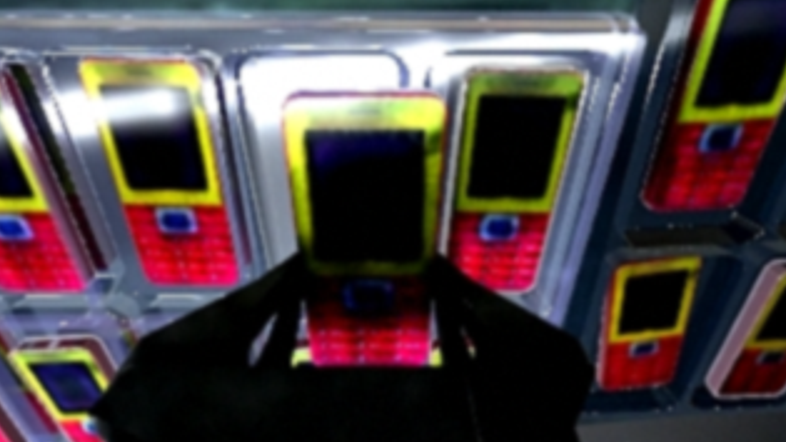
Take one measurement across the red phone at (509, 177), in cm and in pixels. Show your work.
Physical size: about 5.1 cm
Opposite edges: (457, 171), (558, 184)
Size in pixels = sqrt((558 - 457)^2 + (184 - 171)^2) = 102 px
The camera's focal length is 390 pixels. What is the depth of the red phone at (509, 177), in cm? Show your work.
Depth = focal length * physical size / size in pixels = 390 * 5.1 / 102 = 19.5 cm
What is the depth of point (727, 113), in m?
0.195
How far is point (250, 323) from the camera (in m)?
0.098
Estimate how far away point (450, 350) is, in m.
0.132
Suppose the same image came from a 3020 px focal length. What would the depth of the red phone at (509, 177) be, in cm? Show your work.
Depth = focal length * physical size / size in pixels = 3020 * 5.1 / 102 = 151.0 cm
